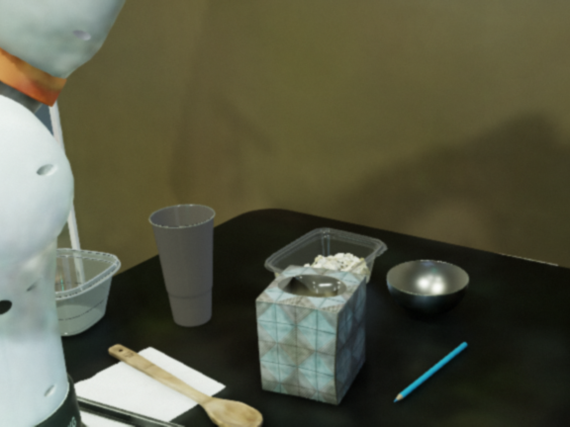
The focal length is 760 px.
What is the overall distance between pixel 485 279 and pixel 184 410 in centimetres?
57.2

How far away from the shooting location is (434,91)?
4.422ft

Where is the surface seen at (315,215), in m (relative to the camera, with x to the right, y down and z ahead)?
(0.063, 0.005, 1.589)

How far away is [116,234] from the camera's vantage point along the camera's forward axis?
204.2 centimetres

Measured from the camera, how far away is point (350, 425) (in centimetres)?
91.6

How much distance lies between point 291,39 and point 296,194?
32.5 cm

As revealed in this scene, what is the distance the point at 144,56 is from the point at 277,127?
39.8 cm

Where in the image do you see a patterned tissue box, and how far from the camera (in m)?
(331,316), 0.914 m

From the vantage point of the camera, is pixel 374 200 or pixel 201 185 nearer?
pixel 374 200

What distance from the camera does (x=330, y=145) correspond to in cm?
152.4

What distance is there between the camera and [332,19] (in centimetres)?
142.9

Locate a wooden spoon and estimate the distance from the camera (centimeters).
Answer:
[232,412], 93.9 centimeters

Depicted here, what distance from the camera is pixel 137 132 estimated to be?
186.3cm

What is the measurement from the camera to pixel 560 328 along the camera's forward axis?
1105 millimetres

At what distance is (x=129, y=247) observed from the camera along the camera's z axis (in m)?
2.02

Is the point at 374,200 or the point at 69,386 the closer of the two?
the point at 69,386

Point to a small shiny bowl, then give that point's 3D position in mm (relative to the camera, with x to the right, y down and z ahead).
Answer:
[404, 281], at (189, 108, 1206)

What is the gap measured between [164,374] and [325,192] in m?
0.65

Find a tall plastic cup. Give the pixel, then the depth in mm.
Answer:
[187,289], 1133 mm

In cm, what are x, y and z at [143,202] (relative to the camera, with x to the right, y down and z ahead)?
(-35.7, -2.9, 192.9)

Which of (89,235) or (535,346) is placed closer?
(535,346)

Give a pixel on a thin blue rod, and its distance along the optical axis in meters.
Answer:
[407, 389], 0.967 meters
